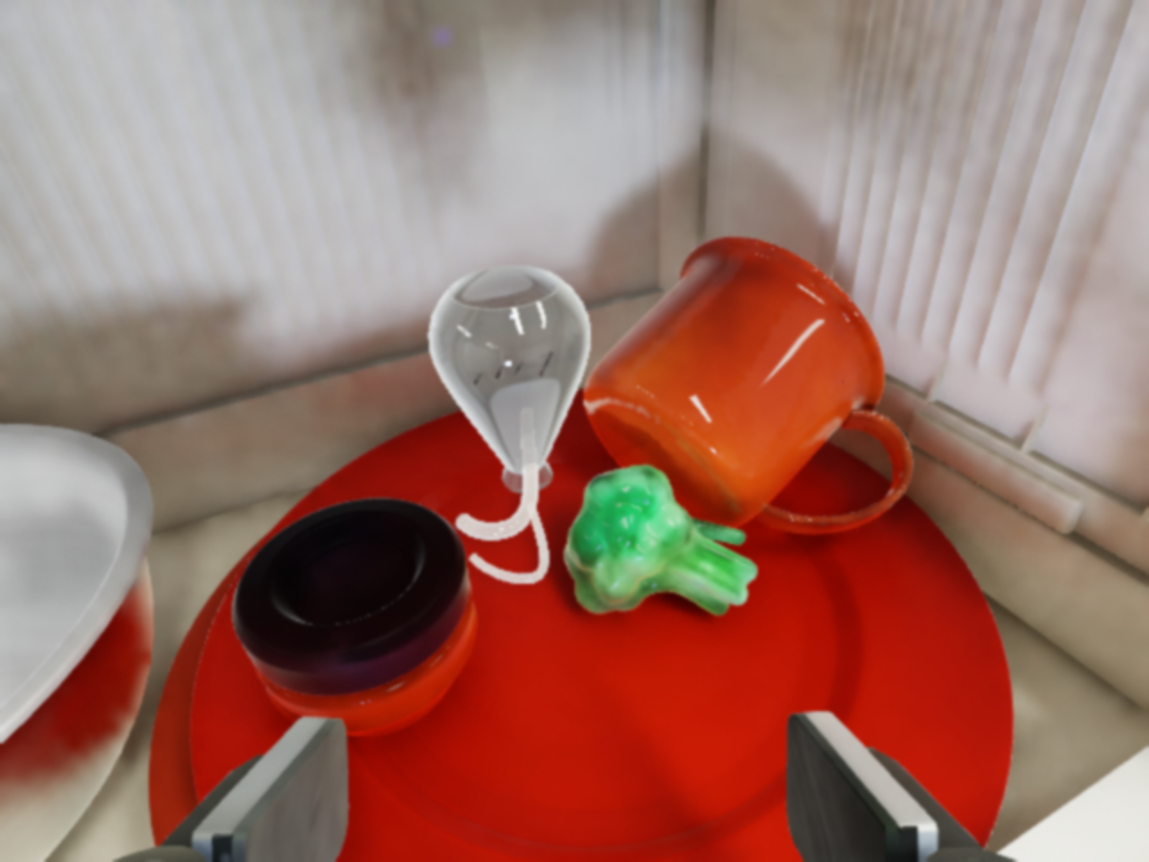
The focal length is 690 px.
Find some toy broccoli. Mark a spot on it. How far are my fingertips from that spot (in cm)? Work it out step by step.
Where the fingertips would meet: pixel (569, 737), depth: about 12.6 cm
Toy broccoli: pixel (629, 550), depth: about 21.1 cm
Ahead = object depth - fingertip depth = 21.1 - 12.6 = 8.5 cm
Right of the fingertips: about 1.8 cm
Down from the fingertips: about -1.9 cm
Total distance = sqrt(ahead^2 + right^2 + down^2) = sqrt(8.5^2 + 1.8^2 + (-1.9)^2) = 8.9 cm
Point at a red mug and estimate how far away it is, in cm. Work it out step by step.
Location: (729, 413)
Opposite edges: (650, 309), (887, 507)
Size in pixels = sqrt((887 - 650)^2 + (507 - 309)^2) = 309 px
True size: about 10.4 cm
Depth = focal length * true size / size in pixels = 690 * 10.4 / 309 = 23.2 cm
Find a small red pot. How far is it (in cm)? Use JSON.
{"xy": [376, 708], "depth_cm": 18.6}
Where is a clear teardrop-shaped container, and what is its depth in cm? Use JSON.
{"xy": [487, 336], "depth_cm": 24.0}
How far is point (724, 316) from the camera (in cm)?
22.4
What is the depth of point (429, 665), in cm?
19.1
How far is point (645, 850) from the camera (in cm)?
17.2
